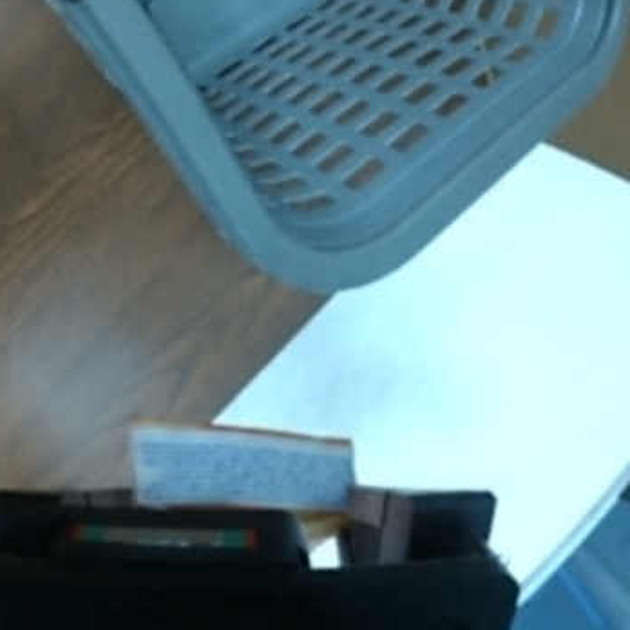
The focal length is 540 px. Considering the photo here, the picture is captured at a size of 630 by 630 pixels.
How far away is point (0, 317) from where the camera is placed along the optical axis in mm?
415

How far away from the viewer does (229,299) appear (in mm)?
565

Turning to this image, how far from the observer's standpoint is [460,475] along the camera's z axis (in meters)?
0.49

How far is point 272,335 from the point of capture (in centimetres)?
63.1

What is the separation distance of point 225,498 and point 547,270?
1.661ft

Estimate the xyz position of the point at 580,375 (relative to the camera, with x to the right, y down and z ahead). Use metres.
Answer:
(0.261, 0.052, 0.486)

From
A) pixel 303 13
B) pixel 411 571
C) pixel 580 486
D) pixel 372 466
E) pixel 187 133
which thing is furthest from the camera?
pixel 372 466

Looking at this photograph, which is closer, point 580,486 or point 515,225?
point 580,486

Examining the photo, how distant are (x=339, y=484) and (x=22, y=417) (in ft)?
1.42

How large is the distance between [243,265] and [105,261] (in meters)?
0.15

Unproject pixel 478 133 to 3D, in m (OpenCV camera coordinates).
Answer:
(0.086, -0.095, 0.263)

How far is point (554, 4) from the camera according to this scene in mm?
289

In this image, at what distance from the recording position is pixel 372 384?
57.9cm

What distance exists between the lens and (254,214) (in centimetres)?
18.8

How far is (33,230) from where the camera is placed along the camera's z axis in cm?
40.0

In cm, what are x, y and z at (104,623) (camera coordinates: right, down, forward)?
(-3.4, 5.0, 7.3)

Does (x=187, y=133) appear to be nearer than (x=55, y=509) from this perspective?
No

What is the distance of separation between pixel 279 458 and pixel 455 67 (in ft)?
1.90

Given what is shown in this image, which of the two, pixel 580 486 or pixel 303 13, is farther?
pixel 580 486

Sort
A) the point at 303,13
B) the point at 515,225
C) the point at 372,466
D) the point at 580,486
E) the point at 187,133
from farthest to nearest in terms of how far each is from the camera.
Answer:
1. the point at 515,225
2. the point at 372,466
3. the point at 580,486
4. the point at 303,13
5. the point at 187,133

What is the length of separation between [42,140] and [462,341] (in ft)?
1.45

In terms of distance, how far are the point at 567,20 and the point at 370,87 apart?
138 mm

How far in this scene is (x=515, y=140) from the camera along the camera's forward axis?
25.8 centimetres
